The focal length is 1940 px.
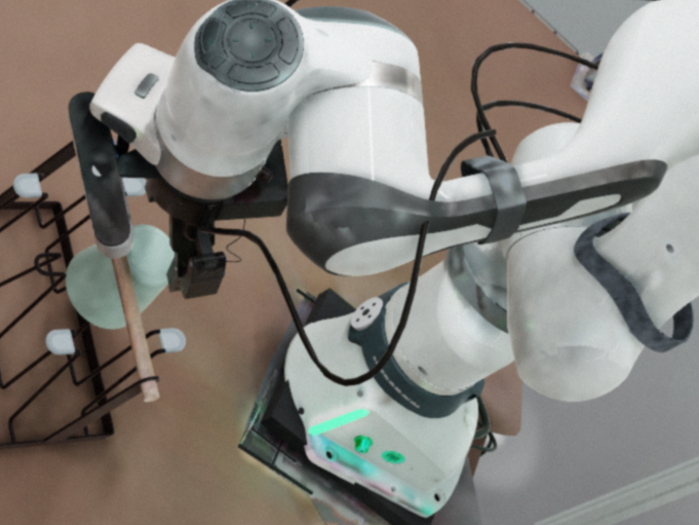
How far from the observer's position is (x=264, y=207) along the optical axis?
4.790 ft

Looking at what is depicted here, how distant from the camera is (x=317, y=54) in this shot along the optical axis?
129.0 cm

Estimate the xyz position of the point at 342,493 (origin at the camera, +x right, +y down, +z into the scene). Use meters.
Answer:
(-0.007, 0.225, 1.889)

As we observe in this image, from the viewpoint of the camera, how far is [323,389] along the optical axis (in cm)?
183.7

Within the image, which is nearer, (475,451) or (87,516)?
(87,516)

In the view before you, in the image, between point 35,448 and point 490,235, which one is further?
point 35,448

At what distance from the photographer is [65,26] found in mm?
1896

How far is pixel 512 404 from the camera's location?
2081mm

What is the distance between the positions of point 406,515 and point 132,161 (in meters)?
0.604

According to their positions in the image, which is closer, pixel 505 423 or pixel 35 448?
pixel 35 448

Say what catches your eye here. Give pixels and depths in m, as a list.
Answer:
- black wire rack (26, 185): 1.603 m

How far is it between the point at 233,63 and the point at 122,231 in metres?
0.198

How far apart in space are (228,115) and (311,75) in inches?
2.42

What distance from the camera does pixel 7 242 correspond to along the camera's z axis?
1.759 meters

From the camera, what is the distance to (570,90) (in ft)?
7.692

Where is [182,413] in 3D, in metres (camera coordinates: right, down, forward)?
(-0.156, 0.140, 1.807)

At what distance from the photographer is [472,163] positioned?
1.339 metres

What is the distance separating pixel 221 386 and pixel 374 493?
18.2 cm
